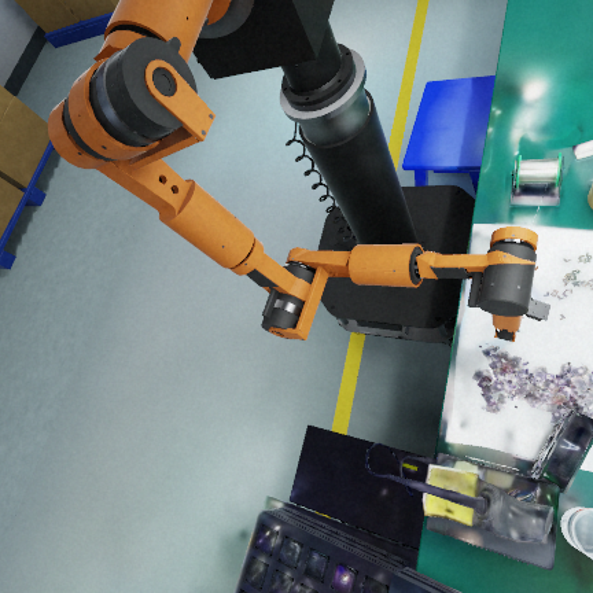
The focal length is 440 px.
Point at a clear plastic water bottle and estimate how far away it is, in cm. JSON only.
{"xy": [590, 519], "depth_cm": 55.8}
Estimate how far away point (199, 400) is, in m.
1.938
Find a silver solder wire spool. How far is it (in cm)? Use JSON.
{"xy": [529, 184], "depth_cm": 94.6}
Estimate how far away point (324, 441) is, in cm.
123.5
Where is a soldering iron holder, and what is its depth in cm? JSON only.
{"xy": [500, 514], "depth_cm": 62.9}
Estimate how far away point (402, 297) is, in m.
1.288
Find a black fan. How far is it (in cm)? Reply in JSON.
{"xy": [562, 472], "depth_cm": 65.1}
